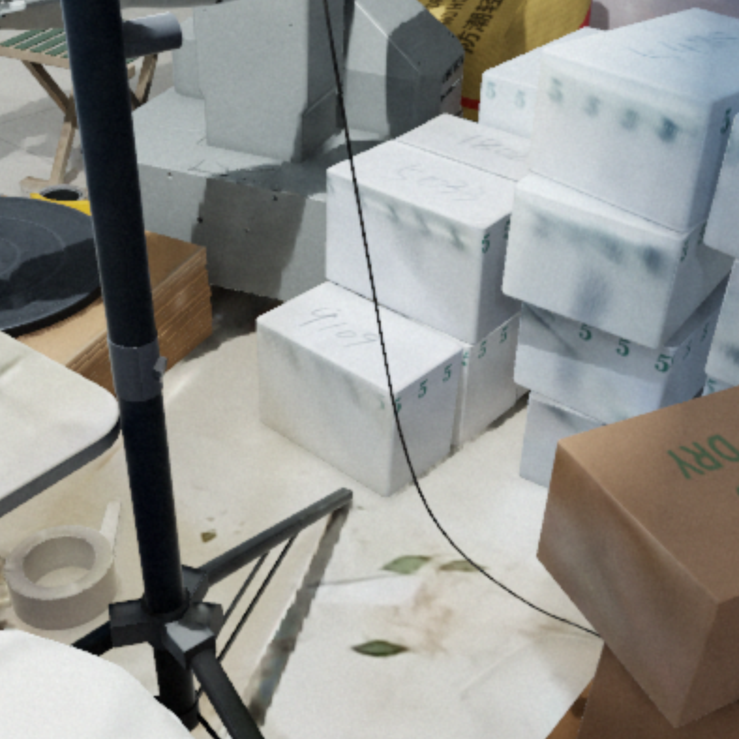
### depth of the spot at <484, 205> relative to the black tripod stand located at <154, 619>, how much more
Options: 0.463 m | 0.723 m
0.463 m

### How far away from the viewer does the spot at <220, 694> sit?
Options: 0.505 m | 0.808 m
0.808 m

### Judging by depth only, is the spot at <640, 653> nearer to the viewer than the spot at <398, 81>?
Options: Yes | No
Yes

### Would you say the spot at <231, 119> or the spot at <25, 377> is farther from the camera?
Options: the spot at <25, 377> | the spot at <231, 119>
the spot at <231, 119>

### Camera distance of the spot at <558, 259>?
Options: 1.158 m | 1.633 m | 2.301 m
1.158 m

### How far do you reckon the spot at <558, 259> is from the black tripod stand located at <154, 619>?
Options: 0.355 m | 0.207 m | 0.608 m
0.608 m

